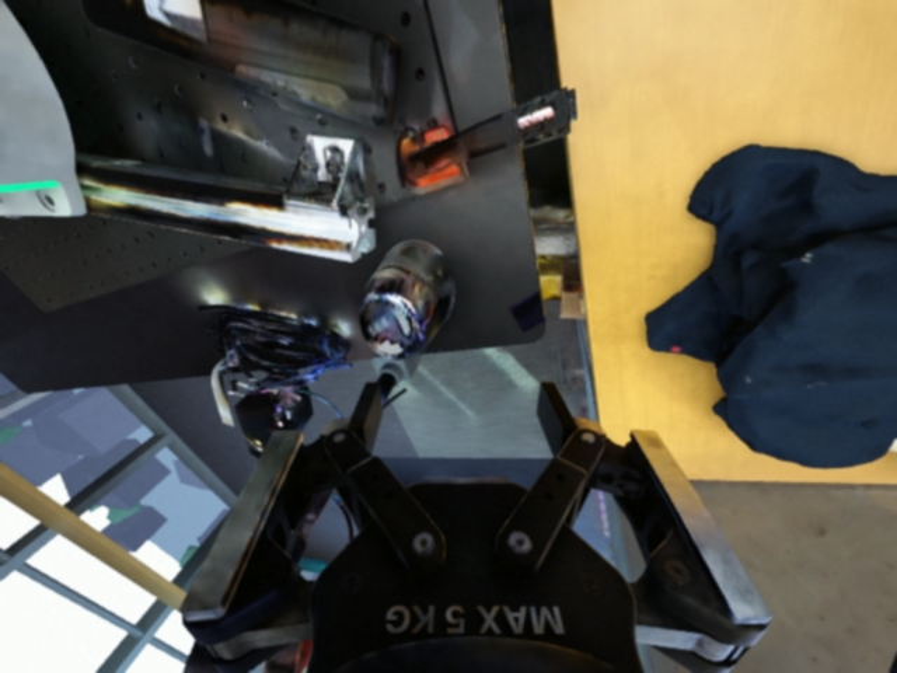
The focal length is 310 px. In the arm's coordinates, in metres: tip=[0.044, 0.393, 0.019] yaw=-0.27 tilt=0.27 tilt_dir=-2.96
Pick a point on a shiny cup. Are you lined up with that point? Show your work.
Shiny cup: at (425, 290)
Spot straight below the gripper: (485, 303)
Offset right in the image ≈ -0.039 m
Offset up in the image ≈ 0.026 m
Image right, in the arm's axes = (cos(yaw), sin(yaw)) = (cos(-0.27), sin(-0.27)) = (0.964, -0.267)
Image up, in the arm's axes = (-sin(yaw), cos(yaw)) = (0.267, 0.964)
Move = offset right * image right + offset up * image up = -0.039 * (0.964, -0.267) + 0.026 * (0.267, 0.964) = (-0.031, 0.035) m
Target = tip + move = (0.044, 0.393) + (-0.031, 0.035) = (0.013, 0.428) m
Length of the move = sqrt((-0.031)^2 + 0.035^2) = 0.047 m
Lined up (within 0.02 m)? 0.047 >= 0.02, so no
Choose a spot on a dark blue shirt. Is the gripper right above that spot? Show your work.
Dark blue shirt: at (813, 323)
Spot straight below the gripper: (485, 303)
Offset right in the image ≈ 0.218 m
Offset up in the image ≈ 0.020 m (measured parallel to the ground, though from here the point appears below the landing spot)
Image right, in the arm's axes = (cos(yaw), sin(yaw)) = (cos(-0.27), sin(-0.27)) = (0.964, -0.267)
Image up, in the arm's axes = (-sin(yaw), cos(yaw)) = (0.267, 0.964)
Move = offset right * image right + offset up * image up = 0.218 * (0.964, -0.267) + 0.020 * (0.267, 0.964) = (0.215, -0.039) m
Target = tip + move = (0.044, 0.393) + (0.215, -0.039) = (0.259, 0.354) m
Length of the move = sqrt(0.215^2 + (-0.039)^2) = 0.219 m
Lined up (within 0.02 m)? 0.219 >= 0.02, so no
